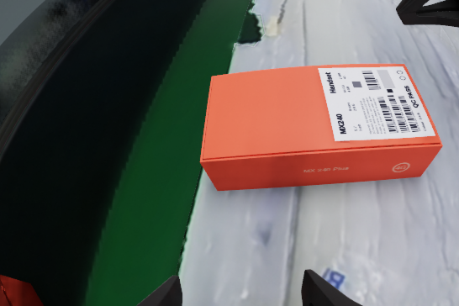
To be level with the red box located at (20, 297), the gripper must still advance 1.8 in.
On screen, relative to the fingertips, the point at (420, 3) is higher.
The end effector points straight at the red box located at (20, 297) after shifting 8.7 in to the left and 3.9 in down.
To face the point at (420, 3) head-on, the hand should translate 5.5 in to the right and 6.1 in up.
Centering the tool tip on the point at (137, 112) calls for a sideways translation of 5.1 in to the left.
